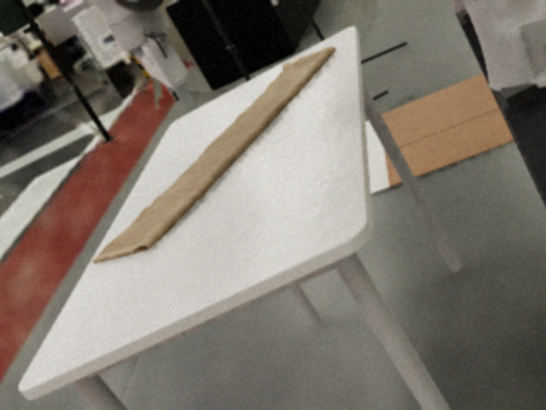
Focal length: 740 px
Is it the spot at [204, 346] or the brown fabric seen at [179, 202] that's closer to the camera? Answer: brown fabric seen at [179, 202]
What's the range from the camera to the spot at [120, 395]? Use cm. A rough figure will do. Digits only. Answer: 265
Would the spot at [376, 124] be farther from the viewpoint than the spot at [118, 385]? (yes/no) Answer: no
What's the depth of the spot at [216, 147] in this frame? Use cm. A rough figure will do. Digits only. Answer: 168
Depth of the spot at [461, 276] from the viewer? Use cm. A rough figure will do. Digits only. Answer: 223
